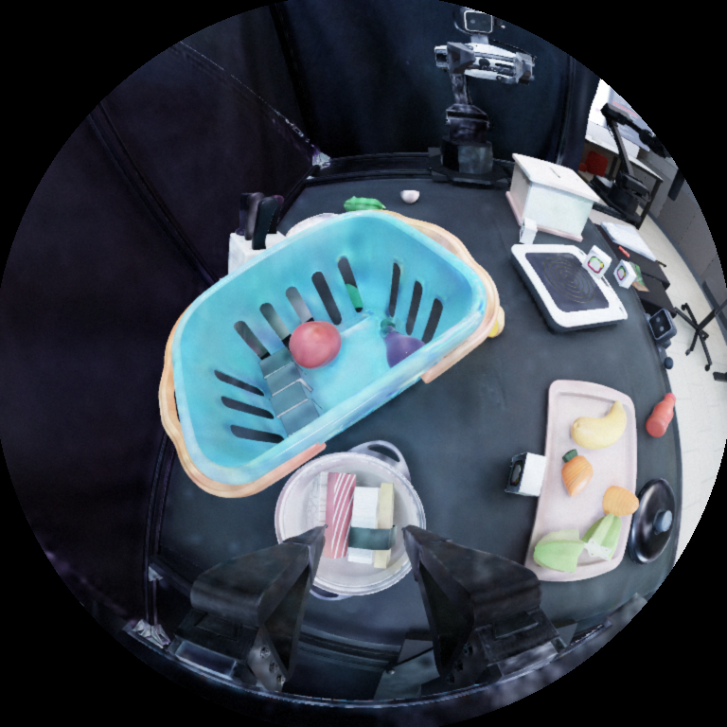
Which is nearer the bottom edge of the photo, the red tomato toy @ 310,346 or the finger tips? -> The finger tips are closer to the bottom edge than the red tomato toy @ 310,346.
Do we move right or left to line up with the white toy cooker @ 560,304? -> Right!
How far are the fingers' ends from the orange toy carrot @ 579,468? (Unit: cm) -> Around 21.3cm to the orange toy carrot @ 579,468.
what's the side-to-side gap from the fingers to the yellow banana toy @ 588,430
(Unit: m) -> 0.226m to the right.
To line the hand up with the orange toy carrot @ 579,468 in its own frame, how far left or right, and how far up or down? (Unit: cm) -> Shift 20.5cm to the right and 1.5cm down.
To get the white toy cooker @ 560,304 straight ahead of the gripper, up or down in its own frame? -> Move the gripper up.
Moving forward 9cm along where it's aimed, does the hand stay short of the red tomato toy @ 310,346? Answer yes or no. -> yes
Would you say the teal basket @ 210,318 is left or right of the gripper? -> Left, judging by the image.
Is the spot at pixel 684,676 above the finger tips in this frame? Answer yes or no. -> No.
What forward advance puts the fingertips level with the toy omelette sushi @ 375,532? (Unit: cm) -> The toy omelette sushi @ 375,532: 6.1cm.
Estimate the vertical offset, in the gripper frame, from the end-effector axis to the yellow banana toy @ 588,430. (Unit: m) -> Go 0.017m up.
